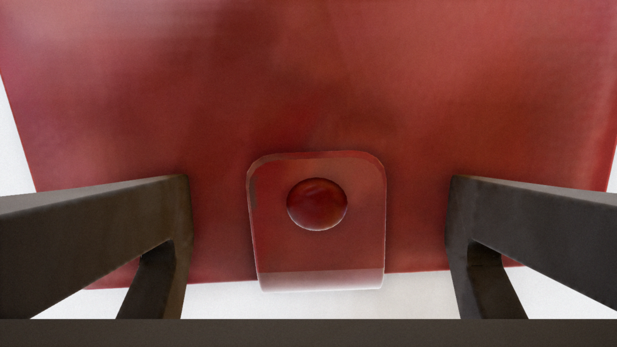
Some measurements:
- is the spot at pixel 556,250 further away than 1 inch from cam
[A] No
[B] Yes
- B
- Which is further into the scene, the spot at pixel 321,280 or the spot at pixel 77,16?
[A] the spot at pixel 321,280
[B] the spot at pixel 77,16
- A
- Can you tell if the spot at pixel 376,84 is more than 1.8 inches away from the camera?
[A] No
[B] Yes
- B
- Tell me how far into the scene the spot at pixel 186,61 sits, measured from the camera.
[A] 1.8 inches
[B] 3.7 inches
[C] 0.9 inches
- B
